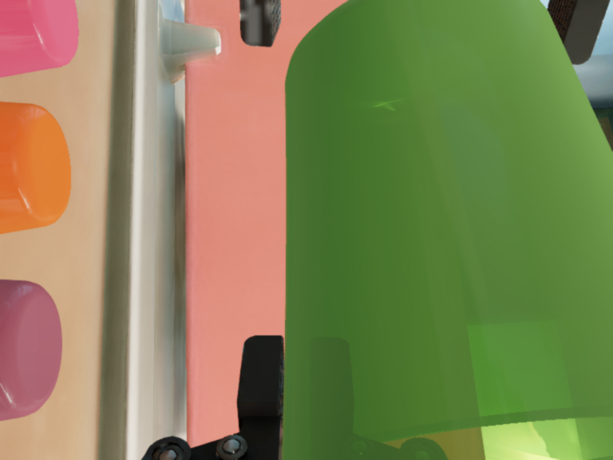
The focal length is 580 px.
> What's the camera depth reading for the spot at pixel (x=248, y=350)?
11.4 centimetres.
> Estimate the camera's range to the spot at pixel (x=221, y=440).
9.7 centimetres.
> Which would the camera see as farther away: the spot at pixel (x=571, y=58) or the spot at pixel (x=179, y=453)?
The spot at pixel (x=571, y=58).
> Give an estimate of the distance between the spot at pixel (x=276, y=456) and the spot at pixel (x=571, y=58).
11.4 centimetres.
